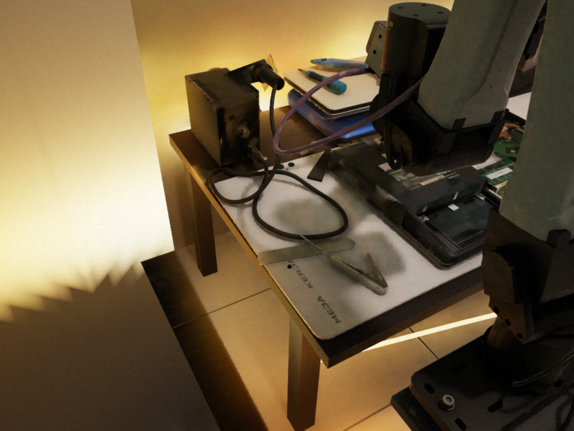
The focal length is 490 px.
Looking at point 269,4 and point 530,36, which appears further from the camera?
point 269,4

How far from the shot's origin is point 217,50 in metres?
0.816

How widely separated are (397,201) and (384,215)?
2.9 centimetres

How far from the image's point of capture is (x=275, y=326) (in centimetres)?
86.5

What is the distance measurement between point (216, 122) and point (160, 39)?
201mm

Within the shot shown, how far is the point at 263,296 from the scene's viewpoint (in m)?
0.919

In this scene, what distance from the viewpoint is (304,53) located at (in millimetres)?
904

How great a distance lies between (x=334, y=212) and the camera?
635mm

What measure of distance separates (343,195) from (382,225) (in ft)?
0.254

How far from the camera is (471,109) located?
0.402 m

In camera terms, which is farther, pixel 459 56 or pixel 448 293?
pixel 448 293

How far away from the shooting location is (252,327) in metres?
0.862

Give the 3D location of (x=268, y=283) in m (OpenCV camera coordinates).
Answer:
(-0.021, 0.077, 0.562)

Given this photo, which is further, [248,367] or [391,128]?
[248,367]

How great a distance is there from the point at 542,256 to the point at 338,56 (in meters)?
0.702

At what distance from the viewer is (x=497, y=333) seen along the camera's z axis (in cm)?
40.3

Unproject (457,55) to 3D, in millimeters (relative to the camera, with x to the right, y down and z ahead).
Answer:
(135, -126, 386)
